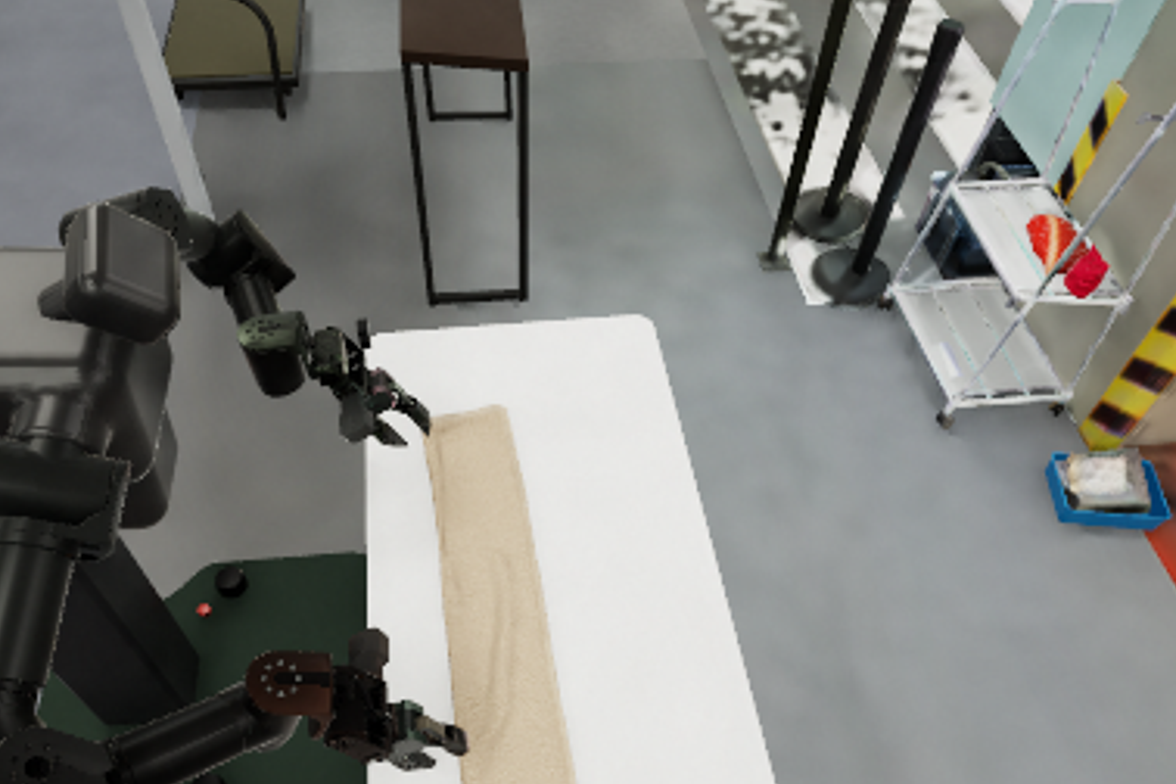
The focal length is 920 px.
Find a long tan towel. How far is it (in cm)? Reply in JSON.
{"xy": [471, 455], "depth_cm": 170.0}
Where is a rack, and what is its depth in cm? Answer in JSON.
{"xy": [1015, 262], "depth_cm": 258.8}
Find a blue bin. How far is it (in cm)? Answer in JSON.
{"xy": [1087, 514], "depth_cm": 258.9}
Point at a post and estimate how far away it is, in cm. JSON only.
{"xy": [938, 66], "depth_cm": 260.8}
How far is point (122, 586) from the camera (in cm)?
158.4
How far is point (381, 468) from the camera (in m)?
1.686
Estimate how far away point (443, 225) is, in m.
3.353
